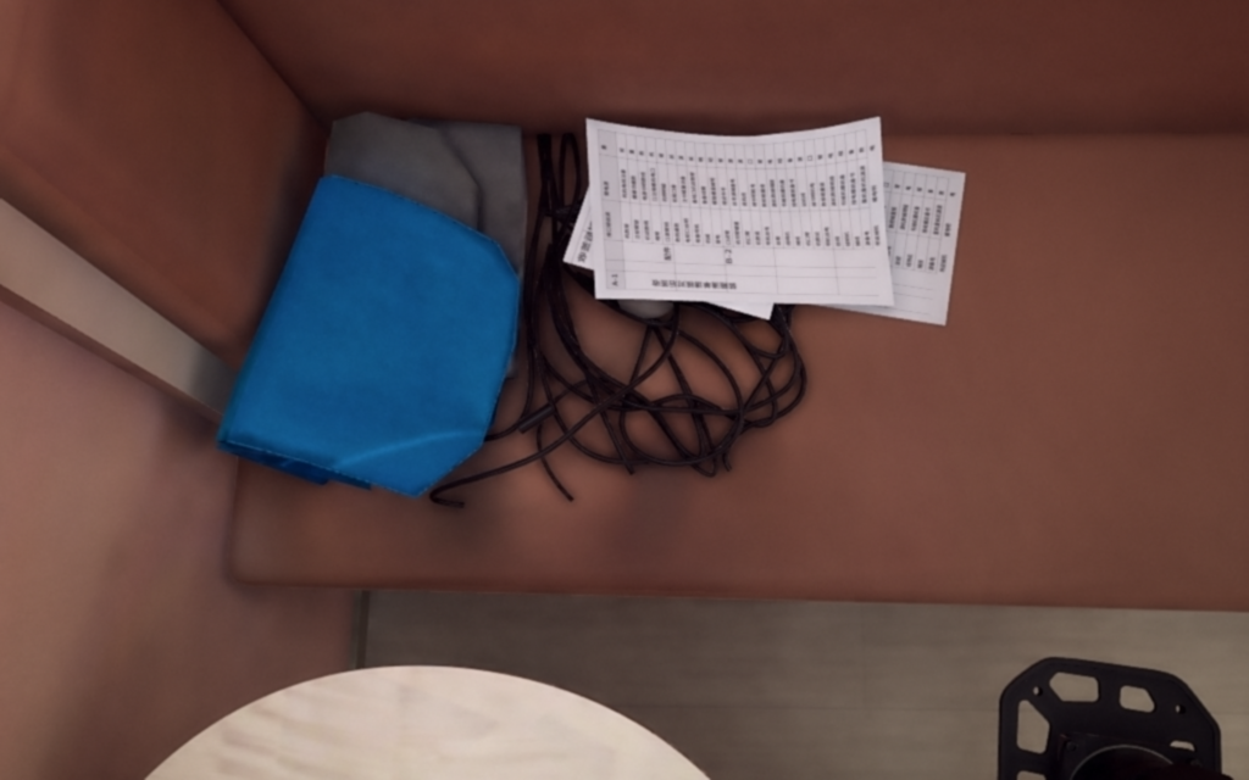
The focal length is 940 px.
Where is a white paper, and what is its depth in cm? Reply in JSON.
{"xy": [582, 248], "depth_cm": 97.2}
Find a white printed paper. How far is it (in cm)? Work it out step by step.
Pixel: (690, 201)
Edge pixels: (591, 212), (884, 211)
Apparent span = √((884 − 591)² + (212 − 211)²) = 293 px
Actual span ≈ 30.6 cm
Depth = focal length × actual span / apparent span = 940 × 30.6 / 293 = 98.2 cm
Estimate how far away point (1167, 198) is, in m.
1.00
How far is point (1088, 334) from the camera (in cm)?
98.2
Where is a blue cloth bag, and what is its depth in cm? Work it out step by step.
Pixel: (398, 383)
Edge pixels: (336, 481), (433, 209)
Apparent span = √((433 − 336)² + (481 − 209)²) = 289 px
Actual span ≈ 29.6 cm
Depth = focal length × actual span / apparent span = 940 × 29.6 / 289 = 96.3 cm
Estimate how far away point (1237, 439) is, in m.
0.95
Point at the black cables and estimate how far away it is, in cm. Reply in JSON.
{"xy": [572, 341], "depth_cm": 97.7}
